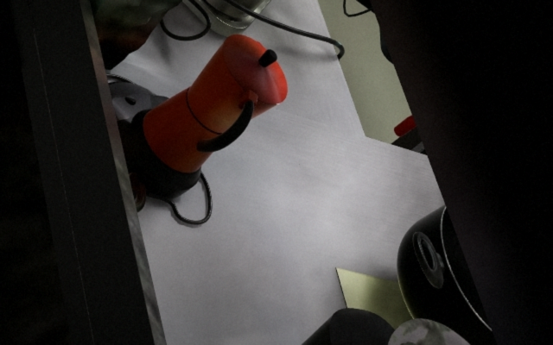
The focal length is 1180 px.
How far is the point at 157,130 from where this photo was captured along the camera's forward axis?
1.496m

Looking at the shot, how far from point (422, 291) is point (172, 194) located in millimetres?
392

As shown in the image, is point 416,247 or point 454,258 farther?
point 454,258

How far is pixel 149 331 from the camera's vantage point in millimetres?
1263

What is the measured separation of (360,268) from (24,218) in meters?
0.526

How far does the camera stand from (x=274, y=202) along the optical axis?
1.710 meters

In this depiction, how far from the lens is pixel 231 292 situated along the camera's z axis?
1537mm

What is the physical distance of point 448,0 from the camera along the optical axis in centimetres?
105.0

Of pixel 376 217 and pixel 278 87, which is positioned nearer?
pixel 278 87

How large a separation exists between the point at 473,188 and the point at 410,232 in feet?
2.450

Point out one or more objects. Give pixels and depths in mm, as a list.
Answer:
- black cable [263,19]: 1850 mm
- red moka pot [226,93]: 1425 mm

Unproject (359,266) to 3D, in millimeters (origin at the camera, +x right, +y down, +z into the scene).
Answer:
(124, 142, 1769)

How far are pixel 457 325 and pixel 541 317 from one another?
0.738 m

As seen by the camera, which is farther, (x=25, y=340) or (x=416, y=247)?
(x=25, y=340)

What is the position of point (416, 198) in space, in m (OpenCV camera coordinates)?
(0.237, 0.045, 1.995)

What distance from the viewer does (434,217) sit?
5.617 ft

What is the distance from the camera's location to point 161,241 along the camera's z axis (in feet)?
4.914

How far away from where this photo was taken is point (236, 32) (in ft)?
6.088
